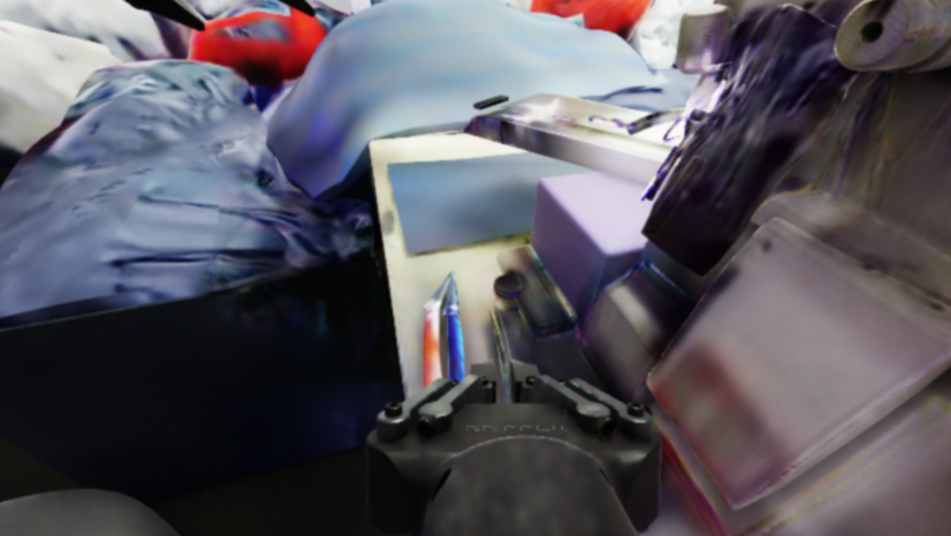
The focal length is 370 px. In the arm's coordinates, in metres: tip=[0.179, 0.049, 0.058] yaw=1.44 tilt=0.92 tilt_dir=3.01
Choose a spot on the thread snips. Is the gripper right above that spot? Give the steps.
Thread snips: pixel (453, 322)
Spot straight below the gripper: (499, 375)
Gap right in the image ≈ -0.032 m
Gap up in the image ≈ 0.035 m
Image right, in the arm's axes = (cos(yaw), sin(yaw)) = (cos(1.44), sin(1.44)) = (0.130, 0.991)
Image up, in the arm's axes = (-sin(yaw), cos(yaw)) = (-0.991, 0.130)
Move = gap right * image right + gap up * image up = -0.032 * (0.130, 0.991) + 0.035 * (-0.991, 0.130) = (-0.039, -0.027) m
Target = tip + move = (0.179, 0.049) + (-0.039, -0.027) = (0.140, 0.022) m
Distance to move = sqrt((-0.039)^2 + (-0.027)^2) = 0.047 m
Lined up (within 0.02 m)? 0.047 >= 0.02, so no
